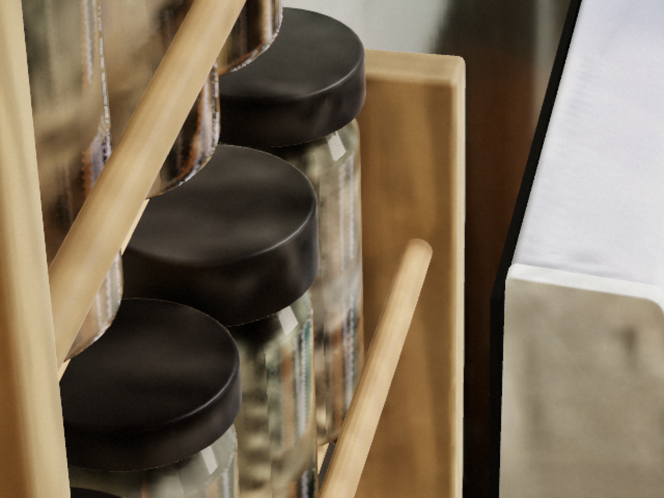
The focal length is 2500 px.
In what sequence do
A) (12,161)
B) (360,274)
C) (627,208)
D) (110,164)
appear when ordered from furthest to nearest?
(627,208) > (360,274) > (110,164) > (12,161)

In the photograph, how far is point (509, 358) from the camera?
88.8 centimetres

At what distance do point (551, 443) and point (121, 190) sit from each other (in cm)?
54.8

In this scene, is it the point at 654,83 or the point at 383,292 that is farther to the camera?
the point at 654,83

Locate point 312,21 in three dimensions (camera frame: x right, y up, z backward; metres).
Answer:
(-0.005, 0.056, -0.617)

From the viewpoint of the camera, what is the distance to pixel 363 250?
0.66m

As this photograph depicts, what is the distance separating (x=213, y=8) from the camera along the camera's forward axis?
1.377ft

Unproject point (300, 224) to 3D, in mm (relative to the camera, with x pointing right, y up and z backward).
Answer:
(-7, 5, -536)

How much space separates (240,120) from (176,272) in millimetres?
71

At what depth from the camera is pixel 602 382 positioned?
88.5cm

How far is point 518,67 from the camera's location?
1.60 m

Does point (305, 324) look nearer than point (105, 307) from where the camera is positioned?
No

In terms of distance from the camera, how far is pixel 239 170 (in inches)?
21.86

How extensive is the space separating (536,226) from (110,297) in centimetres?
50.3

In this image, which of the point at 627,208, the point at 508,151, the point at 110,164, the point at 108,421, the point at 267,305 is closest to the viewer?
the point at 110,164

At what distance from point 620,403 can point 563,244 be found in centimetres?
6.0

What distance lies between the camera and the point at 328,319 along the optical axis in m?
0.62

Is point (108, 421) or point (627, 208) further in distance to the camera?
point (627, 208)

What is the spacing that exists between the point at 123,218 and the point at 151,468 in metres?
0.14

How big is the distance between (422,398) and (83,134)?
0.31 m

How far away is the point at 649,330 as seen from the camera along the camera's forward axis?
869 mm

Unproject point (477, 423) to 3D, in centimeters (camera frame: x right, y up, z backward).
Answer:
(9.0, -10.8, -155.3)

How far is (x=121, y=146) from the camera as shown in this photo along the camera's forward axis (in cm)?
38.3
